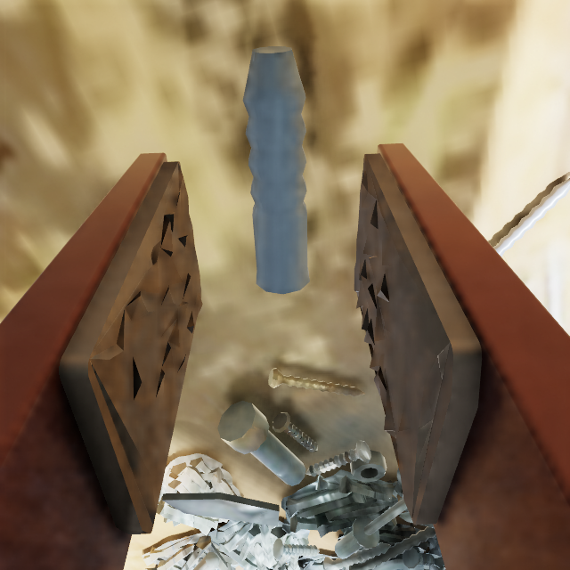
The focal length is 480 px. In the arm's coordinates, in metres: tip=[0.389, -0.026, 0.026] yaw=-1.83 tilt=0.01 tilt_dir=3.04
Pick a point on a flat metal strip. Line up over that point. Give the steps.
Flat metal strip: at (199, 503)
Spot straight below the gripper: (275, 201)
Error right in the image ≈ -0.025 m
Error up in the image ≈ -0.093 m
Image right, in the arm's axes = (cos(yaw), sin(yaw)) = (cos(-1.83), sin(-1.83)) = (-0.256, -0.967)
Image up, in the arm's axes = (-sin(yaw), cos(yaw)) = (0.967, -0.256)
Move = error right × image right + error up × image up = -0.025 × (-0.256, -0.967) + (-0.093) × (0.967, -0.256) = (-0.084, 0.048) m
Target = tip + move = (0.389, -0.026) + (-0.084, 0.048) = (0.305, 0.022) m
Distance to move = √((-0.084)² + 0.048²) = 0.097 m
Lined up already (within 0.02 m)? 0.097 ≥ 0.02, so no
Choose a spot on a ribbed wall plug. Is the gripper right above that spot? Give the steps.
Ribbed wall plug: at (267, 120)
Spot straight below the gripper: (275, 201)
Error right in the image ≈ 0.000 m
Error up in the image ≈ 0.013 m
Image right, in the arm's axes = (cos(yaw), sin(yaw)) = (cos(-1.83), sin(-1.83)) = (-0.256, -0.967)
Image up, in the arm's axes = (-sin(yaw), cos(yaw)) = (0.967, -0.256)
Move = error right × image right + error up × image up = 0.000 × (-0.256, -0.967) + 0.013 × (0.967, -0.256) = (0.013, -0.003) m
Target = tip + move = (0.389, -0.026) + (0.013, -0.003) = (0.402, -0.029) m
Distance to move = √(0.013² + (-0.003)²) = 0.013 m
Lined up (within 0.02 m)? 0.013 < 0.02, so yes
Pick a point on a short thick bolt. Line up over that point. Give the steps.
Short thick bolt: at (257, 440)
Spot straight below the gripper: (275, 201)
Error right in the image ≈ -0.007 m
Error up in the image ≈ -0.063 m
Image right, in the arm's axes = (cos(yaw), sin(yaw)) = (cos(-1.83), sin(-1.83)) = (-0.256, -0.967)
Image up, in the arm's axes = (-sin(yaw), cos(yaw)) = (0.967, -0.256)
Move = error right × image right + error up × image up = -0.007 × (-0.256, -0.967) + (-0.063) × (0.967, -0.256) = (-0.059, 0.023) m
Target = tip + move = (0.389, -0.026) + (-0.059, 0.023) = (0.330, -0.003) m
Distance to move = √((-0.059)² + 0.023²) = 0.063 m
Lined up already (within 0.02 m)? 0.063 ≥ 0.02, so no
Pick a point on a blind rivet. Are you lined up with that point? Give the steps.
Blind rivet: at (367, 528)
Spot straight below the gripper: (275, 201)
Error right in the image ≈ 0.022 m
Error up in the image ≈ -0.104 m
Image right, in the arm's axes = (cos(yaw), sin(yaw)) = (cos(-1.83), sin(-1.83)) = (-0.256, -0.967)
Image up, in the arm's axes = (-sin(yaw), cos(yaw)) = (0.967, -0.256)
Move = error right × image right + error up × image up = 0.022 × (-0.256, -0.967) + (-0.104) × (0.967, -0.256) = (-0.106, 0.005) m
Target = tip + move = (0.389, -0.026) + (-0.106, 0.005) = (0.283, -0.021) m
Distance to move = √((-0.106)² + 0.005²) = 0.106 m
Lined up (within 0.02 m)? 0.106 ≥ 0.02, so no
